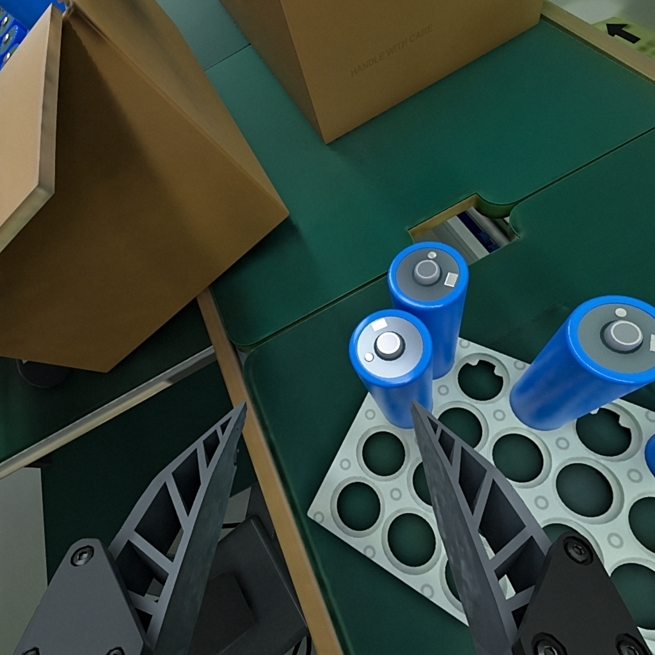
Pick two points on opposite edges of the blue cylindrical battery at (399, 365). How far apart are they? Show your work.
Physical size ≈ 3.9 cm
Opposite edges: (366, 387), (432, 345)
Size in the image = √((432 - 366)² + (387 - 345)²) = 78 px
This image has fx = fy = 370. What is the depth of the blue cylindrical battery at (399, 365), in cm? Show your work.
Distance = focal length × physical size / size in the image = 370 × 3.9 / 78 = 18.5 cm
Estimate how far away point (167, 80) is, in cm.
27.5
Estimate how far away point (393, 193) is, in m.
0.399
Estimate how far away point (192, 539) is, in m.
0.092
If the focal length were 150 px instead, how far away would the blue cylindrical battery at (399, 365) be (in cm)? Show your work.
Distance = focal length × physical size / size in the image = 150 × 3.9 / 78 = 7.5 cm
